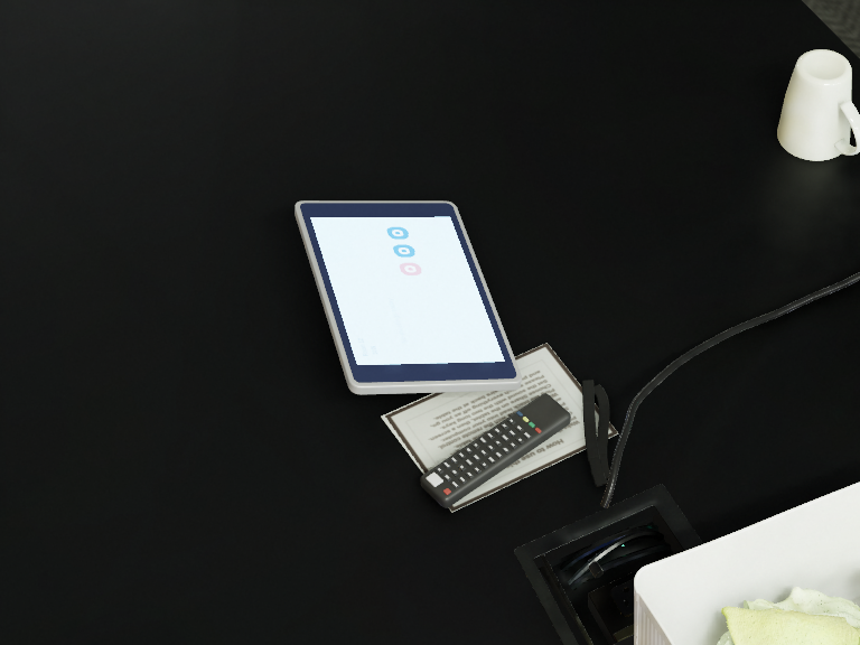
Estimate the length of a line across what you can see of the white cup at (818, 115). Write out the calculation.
Physical size ~ 12.5 cm
Edge pixels: (818, 49), (818, 160)
Size in the image = 160 - 49 = 111 px
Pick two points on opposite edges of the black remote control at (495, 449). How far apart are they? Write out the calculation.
Physical size ~ 4.2 cm
Edge pixels: (484, 433), (507, 466)
Size in the image = sqrt((507 - 484)**2 + (466 - 433)**2) = 40 px
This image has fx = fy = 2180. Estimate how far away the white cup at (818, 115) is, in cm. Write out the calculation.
Depth = focal length * physical size / size in the image = 2180 * 12.5 / 111 = 245.5 cm
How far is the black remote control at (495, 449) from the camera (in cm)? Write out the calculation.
Depth = focal length * physical size / size in the image = 2180 * 4.2 / 40 = 228.9 cm
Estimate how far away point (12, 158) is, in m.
2.467
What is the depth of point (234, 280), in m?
2.333
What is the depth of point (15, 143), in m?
2.483
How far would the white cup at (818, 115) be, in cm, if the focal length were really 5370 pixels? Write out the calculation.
Depth = focal length * physical size / size in the image = 5370 * 12.5 / 111 = 604.7 cm
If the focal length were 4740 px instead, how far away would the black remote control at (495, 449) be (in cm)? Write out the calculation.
Depth = focal length * physical size / size in the image = 4740 * 4.2 / 40 = 497.7 cm
